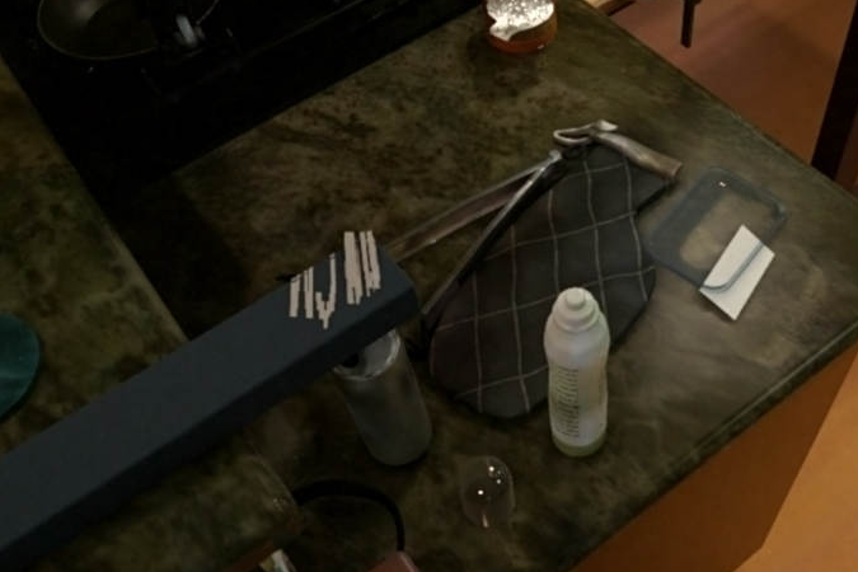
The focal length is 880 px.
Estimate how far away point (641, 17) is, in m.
2.43
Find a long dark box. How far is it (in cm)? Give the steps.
Pixel: (84, 476)
Edges: (96, 398), (152, 485)
Apparent span = √((152 − 96)² + (485 − 398)²) = 103 px
Physical span ≈ 6.6 cm
Distance from the camera = focal length × physical span ÷ apparent span = 880 × 6.6 ÷ 103 = 56.4 cm
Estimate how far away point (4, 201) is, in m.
0.71
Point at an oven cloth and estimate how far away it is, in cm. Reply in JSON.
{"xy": [473, 333], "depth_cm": 80.8}
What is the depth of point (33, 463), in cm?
53.9
